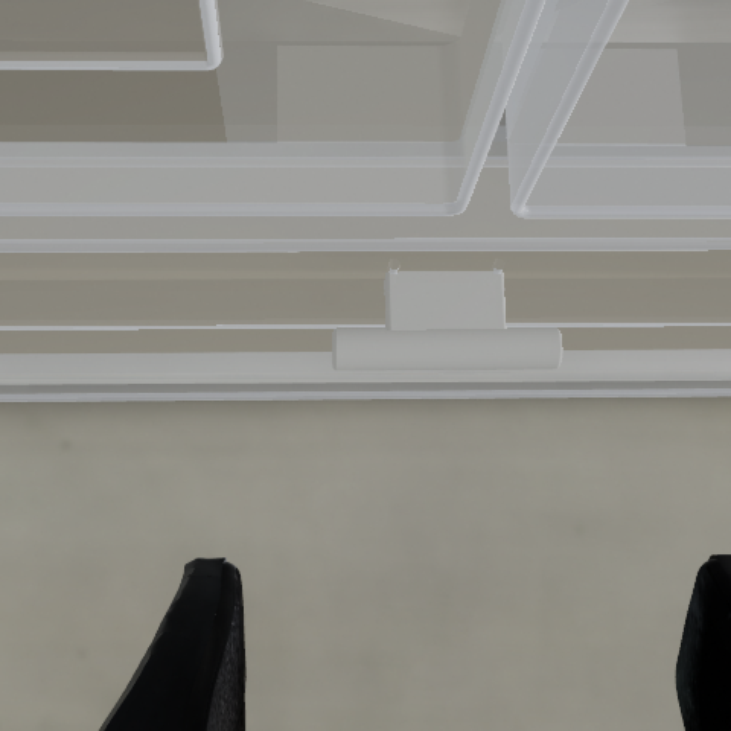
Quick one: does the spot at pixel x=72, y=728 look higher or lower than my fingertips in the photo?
lower
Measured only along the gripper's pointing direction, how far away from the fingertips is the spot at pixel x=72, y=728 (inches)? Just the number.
2.3
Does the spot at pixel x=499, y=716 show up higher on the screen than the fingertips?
no
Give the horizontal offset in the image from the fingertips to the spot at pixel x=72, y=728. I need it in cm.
7.0 left
